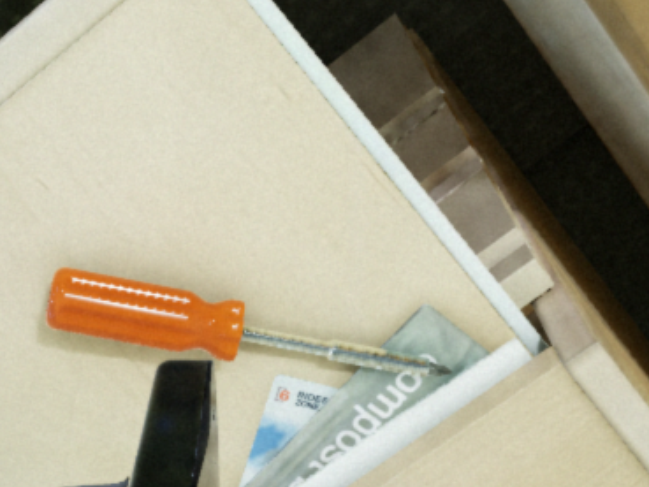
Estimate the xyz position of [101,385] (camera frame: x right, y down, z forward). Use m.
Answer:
(-0.106, 0.067, 0.592)

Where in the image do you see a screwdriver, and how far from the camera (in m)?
(204, 322), 0.555 m

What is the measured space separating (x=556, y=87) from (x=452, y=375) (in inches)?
28.49

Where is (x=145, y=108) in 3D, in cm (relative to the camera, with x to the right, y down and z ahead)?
(-7.7, -5.8, 54.3)

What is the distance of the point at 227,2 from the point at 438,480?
236 millimetres

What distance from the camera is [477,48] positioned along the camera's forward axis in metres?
1.244

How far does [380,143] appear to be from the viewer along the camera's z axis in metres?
0.558

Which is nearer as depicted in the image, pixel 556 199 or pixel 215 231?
pixel 215 231

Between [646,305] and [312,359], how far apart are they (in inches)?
34.42

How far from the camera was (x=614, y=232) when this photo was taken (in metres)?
1.354

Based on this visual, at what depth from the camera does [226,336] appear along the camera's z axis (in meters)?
0.555

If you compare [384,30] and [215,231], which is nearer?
[215,231]

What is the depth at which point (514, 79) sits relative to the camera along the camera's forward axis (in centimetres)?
125.9

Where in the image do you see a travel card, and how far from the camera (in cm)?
(292,401), 59.9 cm

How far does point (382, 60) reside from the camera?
3.457 ft

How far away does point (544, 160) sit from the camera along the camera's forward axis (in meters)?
1.317

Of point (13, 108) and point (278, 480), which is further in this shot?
point (278, 480)

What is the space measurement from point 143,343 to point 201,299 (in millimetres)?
32

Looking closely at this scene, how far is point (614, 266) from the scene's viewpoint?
136.9 centimetres
